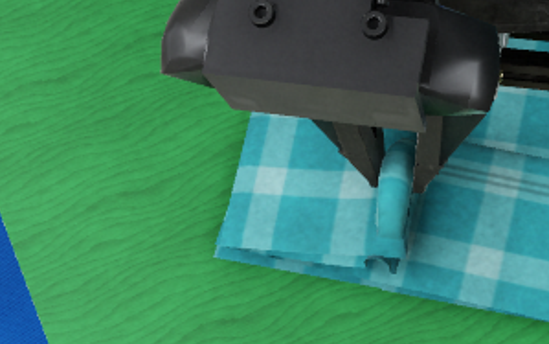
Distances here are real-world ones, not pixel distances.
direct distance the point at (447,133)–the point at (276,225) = 3.9in
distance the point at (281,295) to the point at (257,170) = 2.3in
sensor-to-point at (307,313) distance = 17.3in
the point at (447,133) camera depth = 14.8in
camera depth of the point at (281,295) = 17.5in
